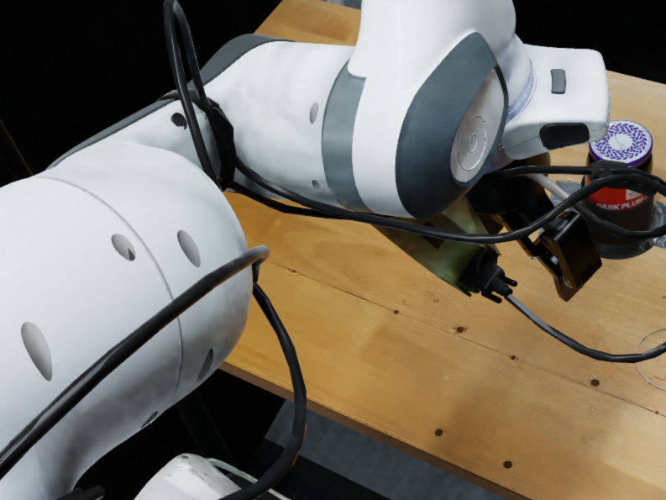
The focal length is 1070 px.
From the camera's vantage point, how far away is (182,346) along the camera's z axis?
1.319 ft

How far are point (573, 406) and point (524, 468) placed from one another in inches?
3.46

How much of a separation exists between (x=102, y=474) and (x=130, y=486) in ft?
0.313

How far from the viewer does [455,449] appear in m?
1.108

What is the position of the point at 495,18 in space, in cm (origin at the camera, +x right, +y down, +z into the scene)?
(9.4, -13.4, 62.6)

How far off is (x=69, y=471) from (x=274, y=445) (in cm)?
179.1

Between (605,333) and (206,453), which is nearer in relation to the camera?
(605,333)

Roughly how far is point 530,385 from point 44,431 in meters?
0.918

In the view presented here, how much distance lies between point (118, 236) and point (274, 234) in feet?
3.102

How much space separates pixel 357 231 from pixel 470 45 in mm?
721

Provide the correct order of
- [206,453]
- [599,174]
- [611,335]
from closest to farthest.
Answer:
[599,174], [611,335], [206,453]

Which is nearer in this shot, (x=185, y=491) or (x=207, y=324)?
(x=207, y=324)

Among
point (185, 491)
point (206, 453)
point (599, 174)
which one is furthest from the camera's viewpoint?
point (206, 453)

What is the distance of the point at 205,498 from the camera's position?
907 mm

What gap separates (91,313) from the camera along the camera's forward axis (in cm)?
36.7

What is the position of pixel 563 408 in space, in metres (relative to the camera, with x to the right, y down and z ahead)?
(0.240, 0.165, 1.115)

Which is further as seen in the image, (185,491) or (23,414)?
(185,491)

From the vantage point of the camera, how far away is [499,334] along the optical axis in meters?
1.186

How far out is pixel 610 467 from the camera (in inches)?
41.96

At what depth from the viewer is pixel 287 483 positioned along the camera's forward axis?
207.7 cm

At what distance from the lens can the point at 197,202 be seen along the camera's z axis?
423 mm

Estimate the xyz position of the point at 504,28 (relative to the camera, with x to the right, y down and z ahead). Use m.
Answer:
(0.101, -0.131, 0.637)

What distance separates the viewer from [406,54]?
584mm
